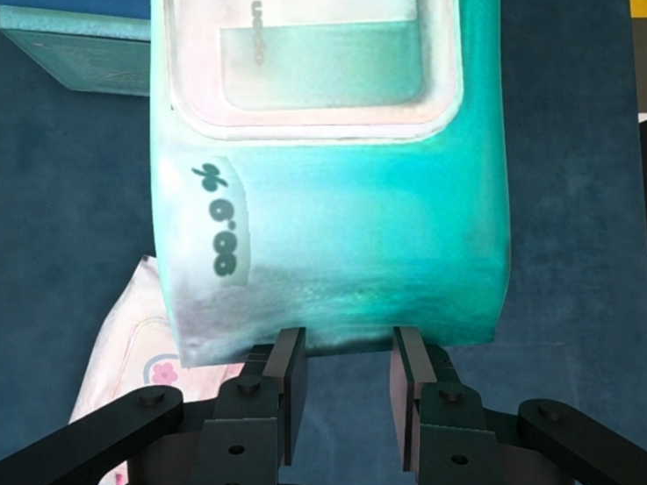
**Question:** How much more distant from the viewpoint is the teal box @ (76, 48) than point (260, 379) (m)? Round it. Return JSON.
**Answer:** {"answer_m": 0.18}

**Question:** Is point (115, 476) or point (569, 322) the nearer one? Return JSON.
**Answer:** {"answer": "point (115, 476)"}

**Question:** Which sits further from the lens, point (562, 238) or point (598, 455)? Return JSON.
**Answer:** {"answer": "point (562, 238)"}

